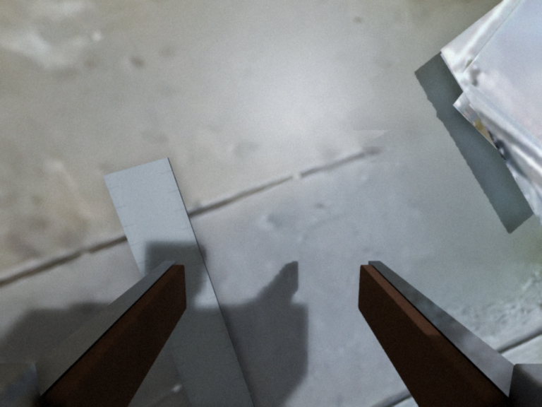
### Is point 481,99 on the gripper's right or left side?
right

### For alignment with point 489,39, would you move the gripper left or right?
right

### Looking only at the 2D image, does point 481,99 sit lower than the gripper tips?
nope

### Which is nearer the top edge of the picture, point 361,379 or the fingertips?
the fingertips

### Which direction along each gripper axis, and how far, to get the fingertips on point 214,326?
left: 3.1 cm; down: 4.8 cm; forward: 4.9 cm

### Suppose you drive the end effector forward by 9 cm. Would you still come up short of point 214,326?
nope

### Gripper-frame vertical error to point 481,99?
up: 7.2 cm

